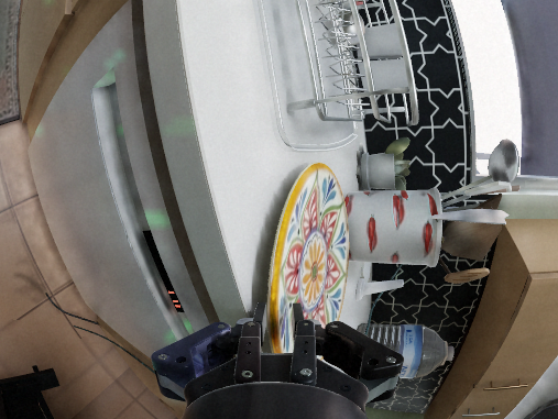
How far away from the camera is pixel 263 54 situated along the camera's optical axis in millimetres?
197

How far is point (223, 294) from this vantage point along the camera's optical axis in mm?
188

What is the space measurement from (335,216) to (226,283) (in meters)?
0.217

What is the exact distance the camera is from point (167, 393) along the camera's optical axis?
0.323 feet

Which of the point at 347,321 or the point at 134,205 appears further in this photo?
the point at 347,321

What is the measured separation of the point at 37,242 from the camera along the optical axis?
610mm

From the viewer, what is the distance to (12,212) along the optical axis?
51.8 centimetres

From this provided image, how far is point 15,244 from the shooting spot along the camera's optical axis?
1.724ft

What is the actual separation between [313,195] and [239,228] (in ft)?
0.395

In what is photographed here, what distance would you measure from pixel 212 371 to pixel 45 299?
103.2 cm

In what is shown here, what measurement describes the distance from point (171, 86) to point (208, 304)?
0.209m

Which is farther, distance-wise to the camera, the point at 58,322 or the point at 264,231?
the point at 58,322

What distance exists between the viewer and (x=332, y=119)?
10.44 inches

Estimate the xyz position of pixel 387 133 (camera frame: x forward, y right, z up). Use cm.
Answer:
(65.5, 31.6, 22.0)

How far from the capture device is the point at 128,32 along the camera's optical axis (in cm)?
15.1

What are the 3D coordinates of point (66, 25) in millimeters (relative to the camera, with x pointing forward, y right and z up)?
(216, -341, 294)

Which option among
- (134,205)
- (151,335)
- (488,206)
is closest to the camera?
(134,205)
